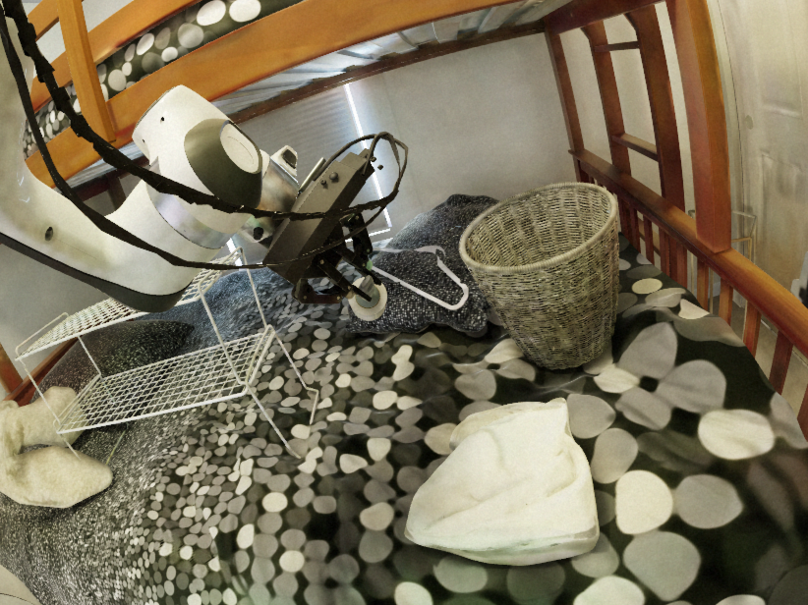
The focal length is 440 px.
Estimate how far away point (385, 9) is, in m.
0.576
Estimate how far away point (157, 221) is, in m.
0.288
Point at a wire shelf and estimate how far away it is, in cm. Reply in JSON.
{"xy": [104, 325], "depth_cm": 59.9}
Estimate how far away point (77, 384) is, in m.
0.929
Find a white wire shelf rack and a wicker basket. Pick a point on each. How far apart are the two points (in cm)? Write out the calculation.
White wire shelf rack: at (145, 415), depth ≈ 65.4 cm
Wicker basket: at (506, 290), depth ≈ 65.9 cm
Gap in the image plane ≈ 70.4 cm
Depth gap = 65.9 − 65.4 = 0.5 cm
Total distance = √(gap in the image plane² + depth gap²) = √(70.4² + 0.5²) = 70.4 cm
